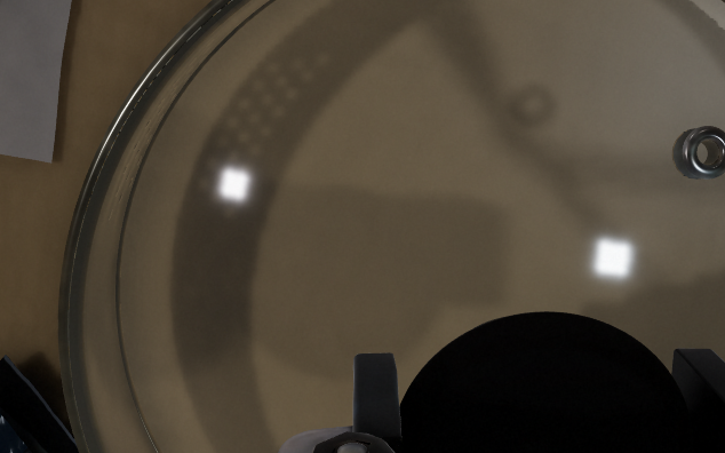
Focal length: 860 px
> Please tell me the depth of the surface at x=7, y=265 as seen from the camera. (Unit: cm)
24.3 cm.
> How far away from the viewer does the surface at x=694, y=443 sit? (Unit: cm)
15.2 cm.
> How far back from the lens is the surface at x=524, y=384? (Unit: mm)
145 mm.
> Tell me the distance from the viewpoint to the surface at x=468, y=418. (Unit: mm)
147 mm.
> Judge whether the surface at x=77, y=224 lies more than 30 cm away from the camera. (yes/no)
No.
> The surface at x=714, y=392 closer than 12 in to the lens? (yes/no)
Yes.
